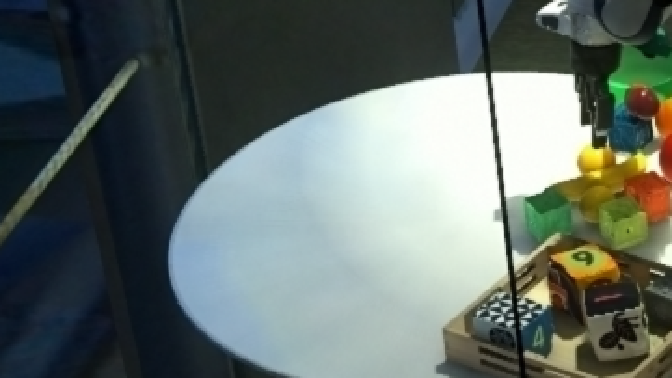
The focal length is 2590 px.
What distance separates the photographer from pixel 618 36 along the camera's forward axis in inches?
142.97

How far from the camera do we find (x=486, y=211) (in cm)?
394.0

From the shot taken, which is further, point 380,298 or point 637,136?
point 637,136

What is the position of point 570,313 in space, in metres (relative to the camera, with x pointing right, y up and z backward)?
(0.332, -0.176, -3.653)

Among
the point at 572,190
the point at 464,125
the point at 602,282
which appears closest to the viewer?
the point at 602,282

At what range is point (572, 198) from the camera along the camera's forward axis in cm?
391.9

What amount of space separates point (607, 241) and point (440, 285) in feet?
0.855

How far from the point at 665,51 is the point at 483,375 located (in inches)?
22.47

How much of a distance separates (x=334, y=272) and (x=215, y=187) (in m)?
0.346

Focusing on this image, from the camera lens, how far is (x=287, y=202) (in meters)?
4.040

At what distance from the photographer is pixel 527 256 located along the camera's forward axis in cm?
381.9

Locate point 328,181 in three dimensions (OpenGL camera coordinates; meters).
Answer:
(-0.012, 0.012, -4.078)

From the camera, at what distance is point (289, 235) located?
395.4 centimetres

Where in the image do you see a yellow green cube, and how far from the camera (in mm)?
[624,220], 3779 mm

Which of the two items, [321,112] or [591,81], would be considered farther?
[321,112]

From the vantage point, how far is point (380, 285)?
3801mm

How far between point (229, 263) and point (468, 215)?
1.214 ft

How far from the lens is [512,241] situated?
3.859 metres
